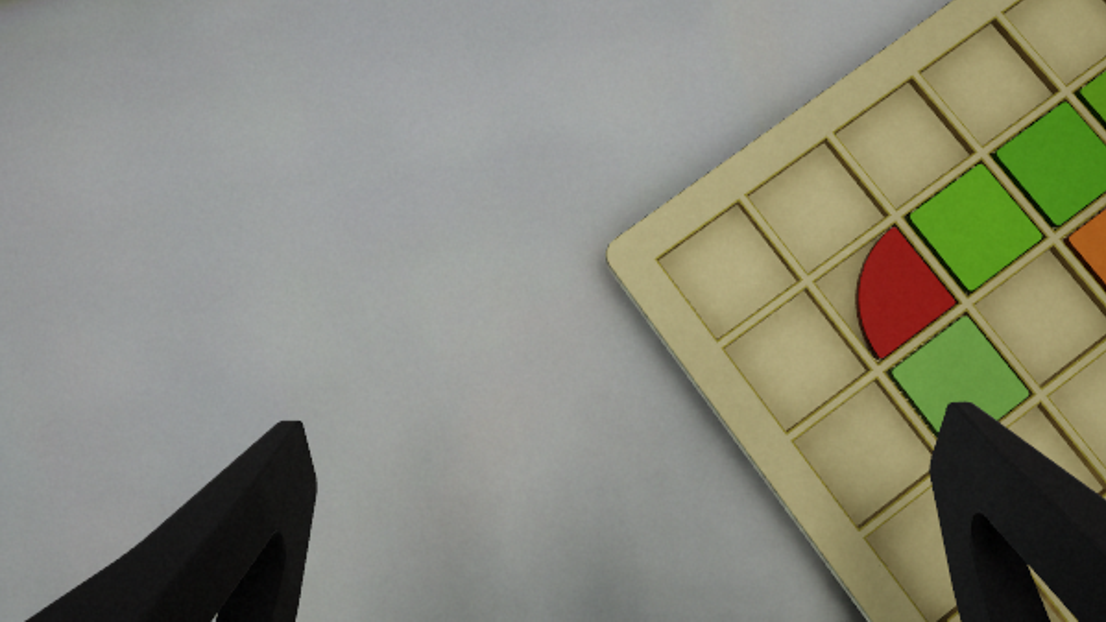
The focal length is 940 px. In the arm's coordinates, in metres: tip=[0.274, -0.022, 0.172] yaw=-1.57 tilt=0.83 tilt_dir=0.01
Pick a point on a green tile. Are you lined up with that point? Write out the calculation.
Green tile: pixel (964, 229)
Where the gripper would land if lowered vertically: (613, 444)
Offset right in the picture ≈ 0.091 m
Offset up in the picture ≈ 0.054 m
Picture right, in the arm's axes = (cos(yaw), sin(yaw)) = (cos(-1.57), sin(-1.57)) = (0.001, -1.000)
Picture up, in the arm's axes = (-sin(yaw), cos(yaw)) = (1.000, 0.001)
Move = offset right · picture right + offset up · picture up = 0.091 · (0.001, -1.000) + 0.054 · (1.000, 0.001) = (0.054, -0.091) m
Goal = tip + move = (0.274, -0.022) + (0.054, -0.091) = (0.328, -0.113) m
Length of the move = √(0.054² + (-0.091)²) = 0.106 m
Lined up (within 0.02 m)? 0.106 ≥ 0.02, so no
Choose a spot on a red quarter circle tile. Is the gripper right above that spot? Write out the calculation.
Red quarter circle tile: pixel (914, 290)
Where the gripper would land if lowered vertically: (613, 444)
Offset right in the picture ≈ 0.077 m
Offset up in the picture ≈ 0.038 m
Picture right, in the arm's axes = (cos(yaw), sin(yaw)) = (cos(-1.57), sin(-1.57)) = (0.001, -1.000)
Picture up, in the arm's axes = (-sin(yaw), cos(yaw)) = (1.000, 0.001)
Move = offset right · picture right + offset up · picture up = 0.077 · (0.001, -1.000) + 0.038 · (1.000, 0.001) = (0.038, -0.077) m
Goal = tip + move = (0.274, -0.022) + (0.038, -0.077) = (0.312, -0.099) m
Length of the move = √(0.038² + (-0.077)²) = 0.086 m
Lined up (within 0.02 m)? 0.086 ≥ 0.02, so no
